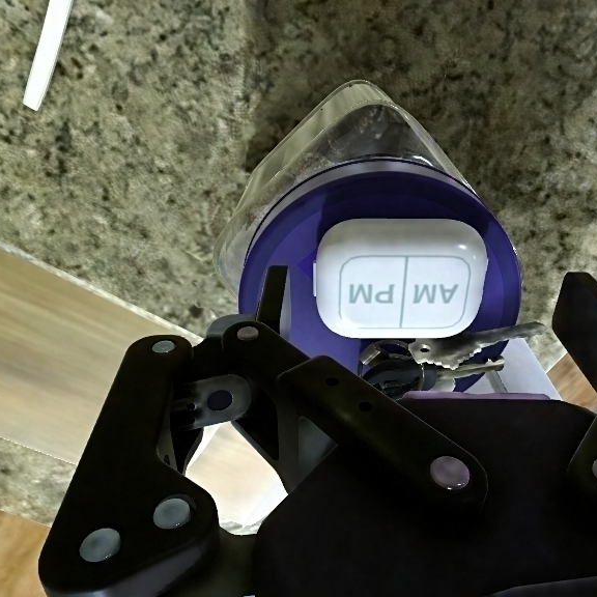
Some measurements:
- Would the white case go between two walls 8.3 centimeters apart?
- yes
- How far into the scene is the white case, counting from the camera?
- 16.6 centimeters
